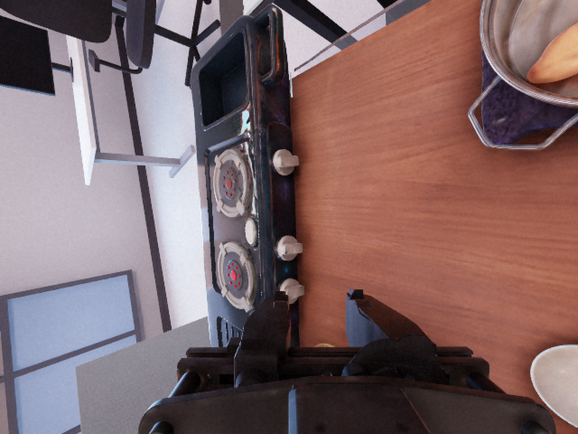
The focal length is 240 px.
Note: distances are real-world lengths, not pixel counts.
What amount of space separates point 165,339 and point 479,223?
552mm

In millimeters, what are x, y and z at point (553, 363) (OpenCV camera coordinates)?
(147, 81, 133)

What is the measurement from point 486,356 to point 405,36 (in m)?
0.232

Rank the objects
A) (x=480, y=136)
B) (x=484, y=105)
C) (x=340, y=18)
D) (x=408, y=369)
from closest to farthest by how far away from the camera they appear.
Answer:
(x=408, y=369)
(x=480, y=136)
(x=484, y=105)
(x=340, y=18)

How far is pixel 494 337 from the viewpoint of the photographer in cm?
15.5

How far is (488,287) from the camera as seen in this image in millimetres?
155

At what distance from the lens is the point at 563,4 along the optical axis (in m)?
0.113

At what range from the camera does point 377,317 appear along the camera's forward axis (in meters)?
0.092

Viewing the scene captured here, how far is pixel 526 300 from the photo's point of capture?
14.3cm

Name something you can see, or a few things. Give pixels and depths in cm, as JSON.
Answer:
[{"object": "black toy stove", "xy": [235, 147], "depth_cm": 28.1}]

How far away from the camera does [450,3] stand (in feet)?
0.516

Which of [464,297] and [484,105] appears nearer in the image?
[484,105]

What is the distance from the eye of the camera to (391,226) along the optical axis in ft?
0.648

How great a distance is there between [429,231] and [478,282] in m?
0.044

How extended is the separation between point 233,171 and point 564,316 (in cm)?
28.2

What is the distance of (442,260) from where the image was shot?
173mm

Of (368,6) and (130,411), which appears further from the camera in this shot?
(368,6)

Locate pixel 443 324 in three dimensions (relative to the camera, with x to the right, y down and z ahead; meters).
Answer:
(0.114, 0.078, 0.176)
